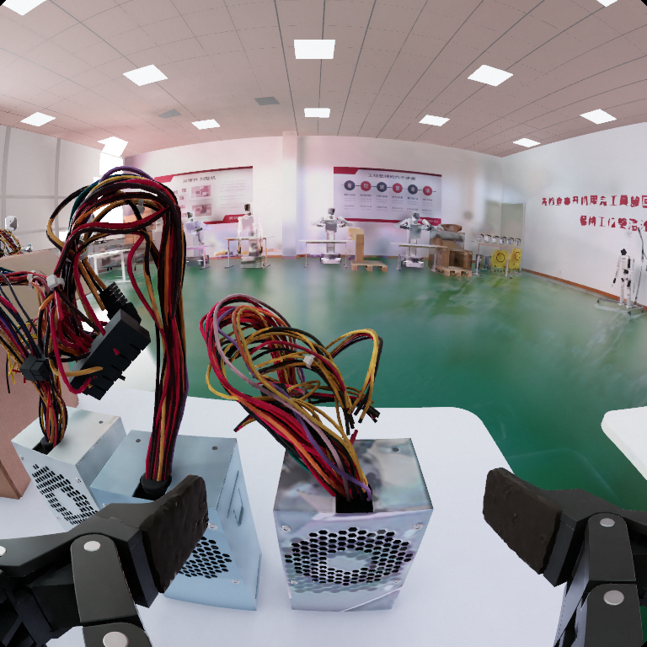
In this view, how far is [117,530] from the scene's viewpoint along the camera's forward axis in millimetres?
47

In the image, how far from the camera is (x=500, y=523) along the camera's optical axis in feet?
0.24

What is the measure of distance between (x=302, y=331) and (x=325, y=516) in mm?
119

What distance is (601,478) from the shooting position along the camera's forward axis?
31.41 inches

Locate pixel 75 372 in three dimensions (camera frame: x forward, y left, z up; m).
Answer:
(0.113, 0.116, -0.023)

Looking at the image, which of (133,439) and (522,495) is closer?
(522,495)

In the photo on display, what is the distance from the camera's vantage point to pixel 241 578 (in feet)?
0.52

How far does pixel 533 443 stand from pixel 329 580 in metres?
1.37

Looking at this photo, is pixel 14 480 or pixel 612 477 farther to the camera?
pixel 612 477

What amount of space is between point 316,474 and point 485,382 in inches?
73.28

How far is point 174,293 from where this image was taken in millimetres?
146

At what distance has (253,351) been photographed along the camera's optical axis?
215mm

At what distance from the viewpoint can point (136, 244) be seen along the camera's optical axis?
0.12 meters

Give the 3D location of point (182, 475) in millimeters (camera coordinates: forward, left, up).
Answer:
(154, 82, -89)

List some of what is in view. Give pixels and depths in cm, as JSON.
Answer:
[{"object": "grey power supply", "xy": [350, 504], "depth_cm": 14.7}]

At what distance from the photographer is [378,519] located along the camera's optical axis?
0.14 meters

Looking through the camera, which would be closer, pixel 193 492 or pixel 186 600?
pixel 193 492

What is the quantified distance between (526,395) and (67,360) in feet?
6.37
